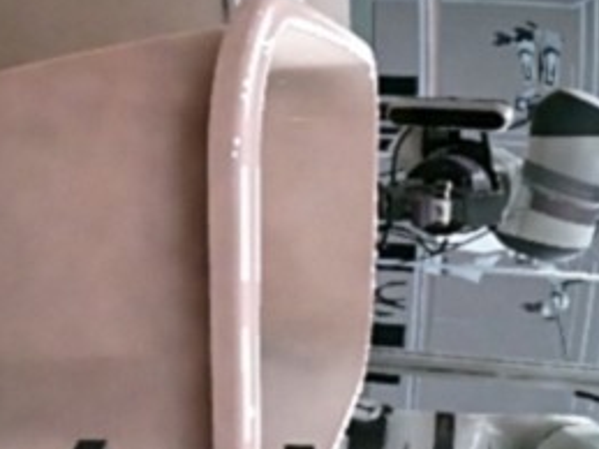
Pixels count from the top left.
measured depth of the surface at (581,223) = 28.2 inches.
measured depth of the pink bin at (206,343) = 9.0 inches.
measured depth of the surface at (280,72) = 18.6 inches.
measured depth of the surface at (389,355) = 52.9 inches.
